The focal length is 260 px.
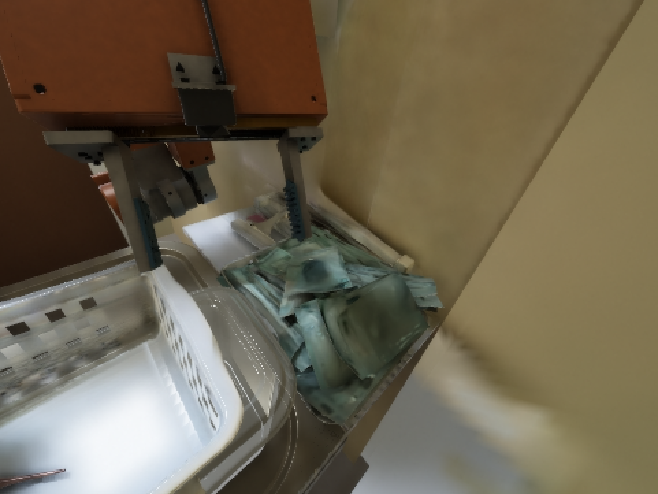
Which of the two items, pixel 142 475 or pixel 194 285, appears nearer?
pixel 142 475

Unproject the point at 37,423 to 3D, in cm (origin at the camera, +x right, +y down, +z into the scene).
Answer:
(-22.4, 13.5, 21.6)

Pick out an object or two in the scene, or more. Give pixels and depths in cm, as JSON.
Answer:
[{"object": "pale green pouch", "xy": [323, 348], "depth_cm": 32.7}, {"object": "white plastic basket", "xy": [32, 422], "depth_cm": 21.6}]

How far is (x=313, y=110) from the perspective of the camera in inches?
6.97

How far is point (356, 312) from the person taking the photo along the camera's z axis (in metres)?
0.346

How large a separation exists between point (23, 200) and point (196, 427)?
1987 mm

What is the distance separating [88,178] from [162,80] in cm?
196.4

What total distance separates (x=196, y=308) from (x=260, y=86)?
0.575ft

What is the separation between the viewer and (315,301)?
14.21 inches

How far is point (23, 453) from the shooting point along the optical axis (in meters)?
0.202

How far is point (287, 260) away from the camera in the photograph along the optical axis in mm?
445

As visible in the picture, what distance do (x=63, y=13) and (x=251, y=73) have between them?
8.5 centimetres

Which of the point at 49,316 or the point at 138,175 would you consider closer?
the point at 138,175

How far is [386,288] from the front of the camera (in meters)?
0.380

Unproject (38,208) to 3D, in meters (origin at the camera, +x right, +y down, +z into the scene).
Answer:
(-1.594, -0.218, 1.511)

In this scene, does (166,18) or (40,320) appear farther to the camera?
(40,320)

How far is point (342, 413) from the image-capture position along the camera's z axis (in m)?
0.286

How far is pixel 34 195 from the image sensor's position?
1470mm
